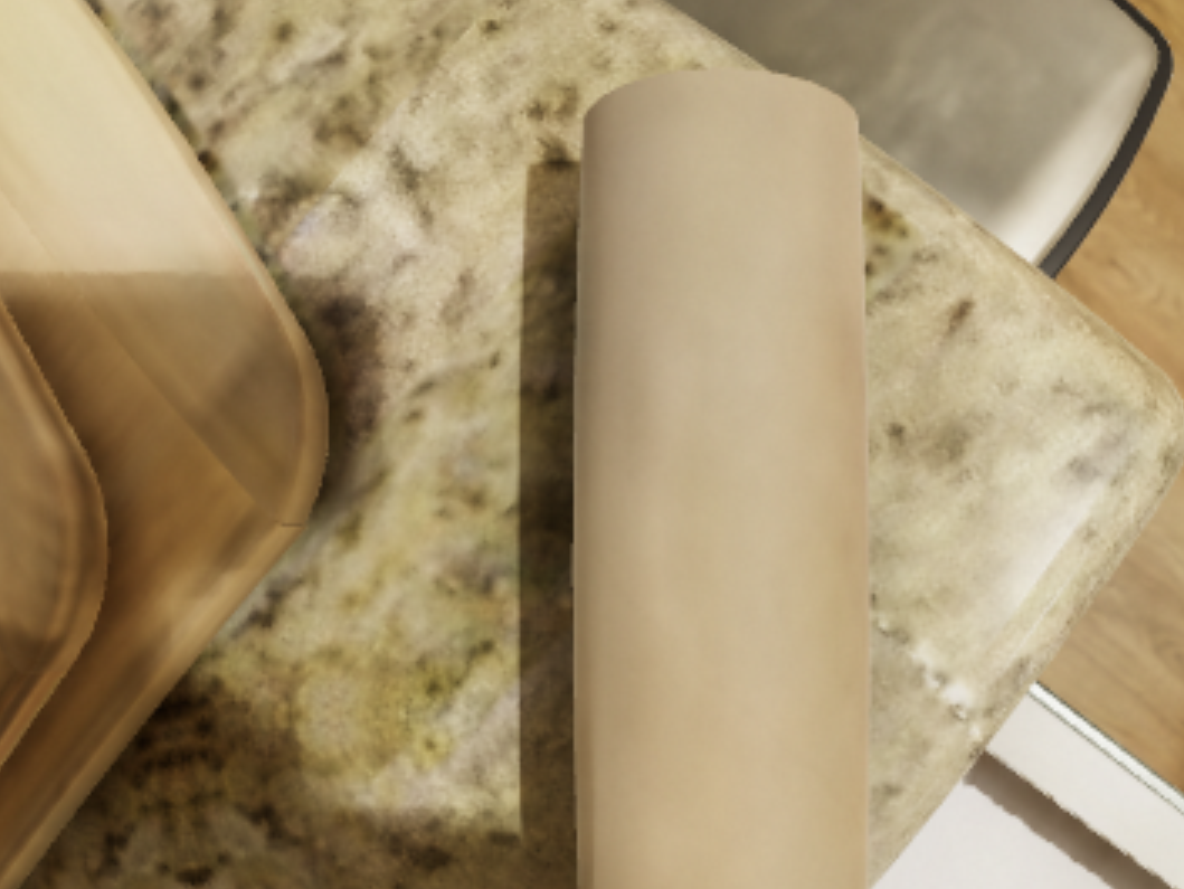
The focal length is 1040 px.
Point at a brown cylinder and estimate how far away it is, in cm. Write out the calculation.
Location: (732, 414)
Edges: (573, 743), (867, 743)
Apparent span = 867 − 573 = 294 px
Real span ≈ 4.3 cm
Distance from the camera = focal length × real span / apparent span = 1040 × 4.3 / 294 = 15.2 cm
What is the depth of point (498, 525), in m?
0.18
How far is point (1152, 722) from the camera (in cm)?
102.2
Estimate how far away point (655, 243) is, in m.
0.14
